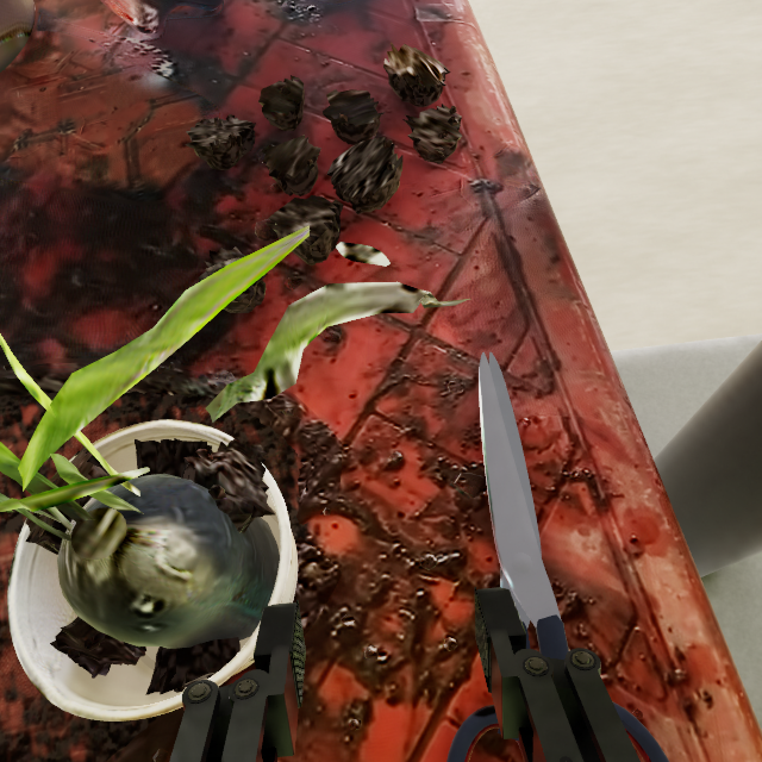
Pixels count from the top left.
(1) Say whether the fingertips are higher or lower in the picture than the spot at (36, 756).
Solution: higher
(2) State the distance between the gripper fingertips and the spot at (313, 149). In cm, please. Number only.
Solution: 26.8
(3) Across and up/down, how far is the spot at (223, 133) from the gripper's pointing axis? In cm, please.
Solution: left by 7.9; up by 11.0
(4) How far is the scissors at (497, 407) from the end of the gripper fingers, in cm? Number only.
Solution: 15.3
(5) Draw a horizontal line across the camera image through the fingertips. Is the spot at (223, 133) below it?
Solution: no
